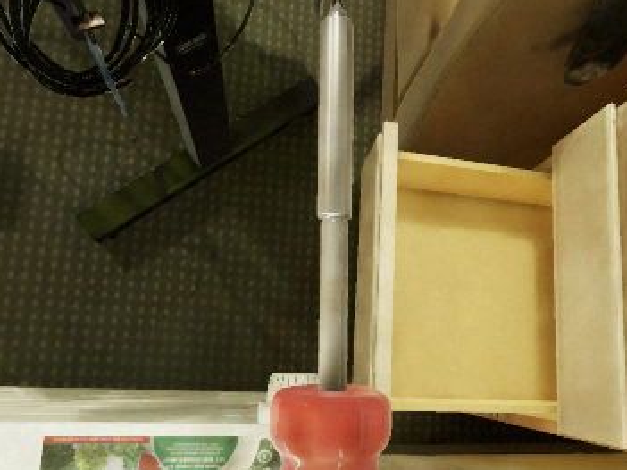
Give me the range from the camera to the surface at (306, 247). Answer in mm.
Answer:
1073
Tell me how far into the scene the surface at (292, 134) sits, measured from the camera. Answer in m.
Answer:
1.149
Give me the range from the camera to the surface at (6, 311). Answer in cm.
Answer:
96.9
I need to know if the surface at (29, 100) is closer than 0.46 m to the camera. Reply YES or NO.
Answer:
NO
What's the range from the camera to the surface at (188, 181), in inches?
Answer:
39.8
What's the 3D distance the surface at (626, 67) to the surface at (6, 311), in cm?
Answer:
115.2
